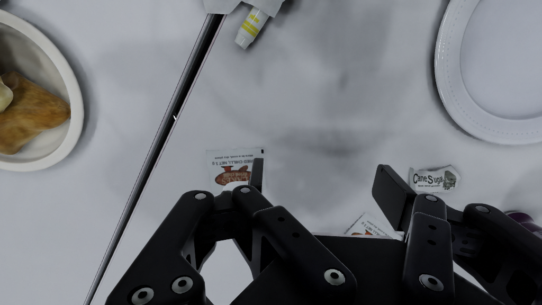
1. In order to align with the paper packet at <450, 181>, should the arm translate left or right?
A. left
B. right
B. right
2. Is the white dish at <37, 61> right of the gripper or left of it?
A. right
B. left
B. left
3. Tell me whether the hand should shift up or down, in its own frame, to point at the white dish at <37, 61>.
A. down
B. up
B. up
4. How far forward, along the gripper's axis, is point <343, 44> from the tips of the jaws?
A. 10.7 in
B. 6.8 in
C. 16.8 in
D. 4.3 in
D. 4.3 in
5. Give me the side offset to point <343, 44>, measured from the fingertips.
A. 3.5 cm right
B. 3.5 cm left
A. 3.5 cm right
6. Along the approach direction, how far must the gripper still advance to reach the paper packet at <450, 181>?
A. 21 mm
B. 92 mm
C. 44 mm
B. 92 mm
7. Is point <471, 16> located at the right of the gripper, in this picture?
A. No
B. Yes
B. Yes
